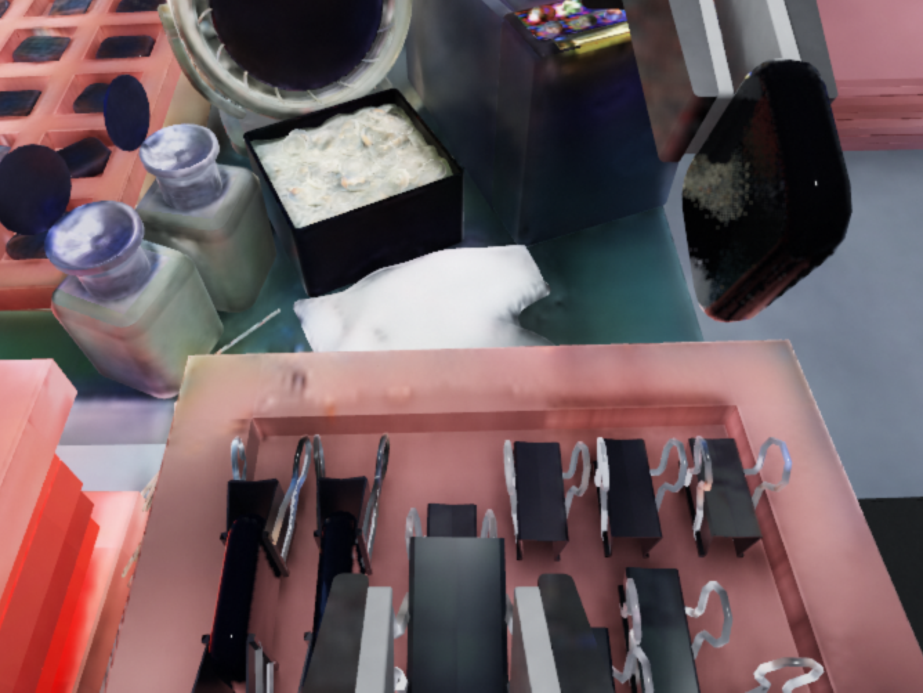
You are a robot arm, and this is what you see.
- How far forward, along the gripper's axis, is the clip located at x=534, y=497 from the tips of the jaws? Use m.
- 0.114m forward.
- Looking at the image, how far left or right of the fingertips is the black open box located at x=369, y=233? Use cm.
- 3.6cm to the left, roughly.
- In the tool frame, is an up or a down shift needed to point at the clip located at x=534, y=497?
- Move down.
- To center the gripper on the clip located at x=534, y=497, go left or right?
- Right, I think.
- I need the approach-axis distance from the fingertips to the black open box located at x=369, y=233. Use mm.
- Looks like 304mm.
